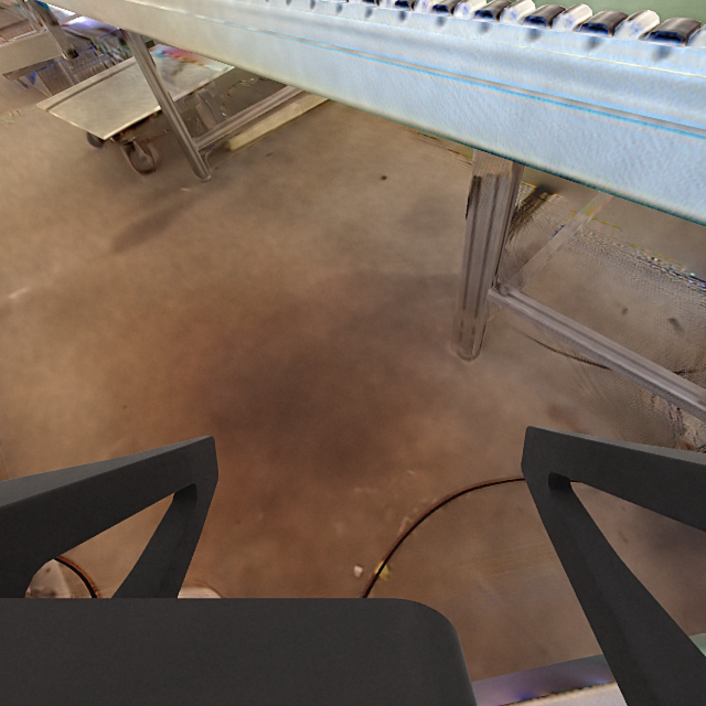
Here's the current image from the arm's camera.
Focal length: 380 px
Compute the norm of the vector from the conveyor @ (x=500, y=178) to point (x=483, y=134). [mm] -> Close to 328mm.
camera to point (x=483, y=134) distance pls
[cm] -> Approximately 40.0cm.
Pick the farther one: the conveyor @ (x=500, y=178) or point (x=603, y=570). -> the conveyor @ (x=500, y=178)
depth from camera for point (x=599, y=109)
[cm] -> Somewhere near 31.2cm.
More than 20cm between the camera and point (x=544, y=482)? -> No.
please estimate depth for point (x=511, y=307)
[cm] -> 91.3cm, roughly.
